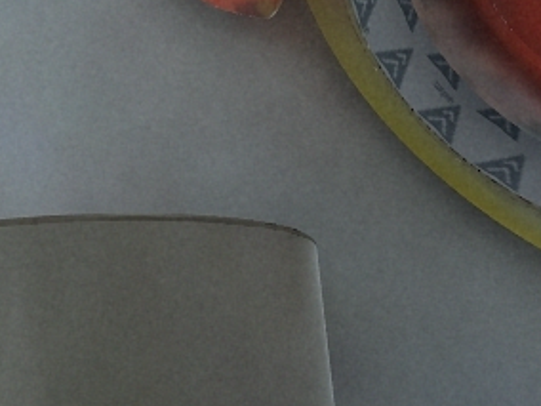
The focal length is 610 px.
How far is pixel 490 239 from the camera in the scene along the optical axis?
0.17 m

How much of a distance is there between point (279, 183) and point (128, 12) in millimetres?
69

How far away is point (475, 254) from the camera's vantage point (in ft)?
0.55

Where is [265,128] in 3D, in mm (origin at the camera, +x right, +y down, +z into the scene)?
(-3, -20, 172)

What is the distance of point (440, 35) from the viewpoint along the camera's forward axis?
0.487ft

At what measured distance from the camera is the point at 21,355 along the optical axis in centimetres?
7.2

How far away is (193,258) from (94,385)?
0.02m

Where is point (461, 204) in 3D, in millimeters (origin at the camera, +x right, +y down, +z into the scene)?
(44, 1, 169)

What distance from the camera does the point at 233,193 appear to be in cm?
16.8

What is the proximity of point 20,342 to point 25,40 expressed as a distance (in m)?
0.13

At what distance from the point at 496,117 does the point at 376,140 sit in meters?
0.03

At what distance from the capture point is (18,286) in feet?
0.24

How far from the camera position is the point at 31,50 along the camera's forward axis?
0.18 meters

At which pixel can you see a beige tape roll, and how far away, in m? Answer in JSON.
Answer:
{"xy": [113, 344], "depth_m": 0.075}

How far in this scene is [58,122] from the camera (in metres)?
0.17
